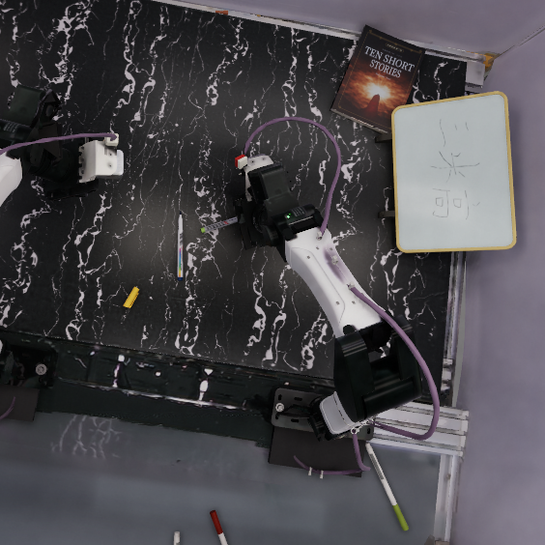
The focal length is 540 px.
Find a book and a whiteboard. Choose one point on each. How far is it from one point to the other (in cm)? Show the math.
Book: pixel (363, 83), depth ≈ 113.5 cm
Whiteboard: pixel (435, 215), depth ≈ 105.8 cm
Gap in the image plane ≈ 30.3 cm
Depth gap = 113.5 - 105.8 = 7.7 cm
Straight-line distance = sqrt(gap in the image plane^2 + depth gap^2) = sqrt(30.3^2 + 7.7^2) = 31.3 cm
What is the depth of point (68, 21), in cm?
109.7
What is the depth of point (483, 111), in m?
1.04
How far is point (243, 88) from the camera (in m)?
1.12
